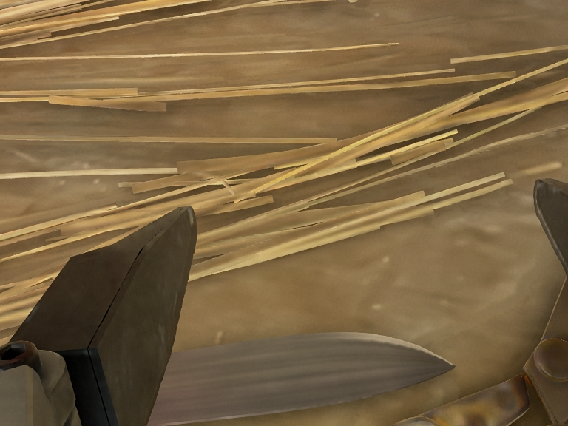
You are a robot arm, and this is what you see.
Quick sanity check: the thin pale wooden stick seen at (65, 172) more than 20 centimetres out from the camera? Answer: yep
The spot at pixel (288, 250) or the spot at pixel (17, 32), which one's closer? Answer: The spot at pixel (288, 250) is closer to the camera.
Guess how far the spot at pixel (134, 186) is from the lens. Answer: Estimated at 27 centimetres.
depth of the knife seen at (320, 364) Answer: That's 22 centimetres.
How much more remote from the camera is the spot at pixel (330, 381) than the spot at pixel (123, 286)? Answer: About 12 centimetres.
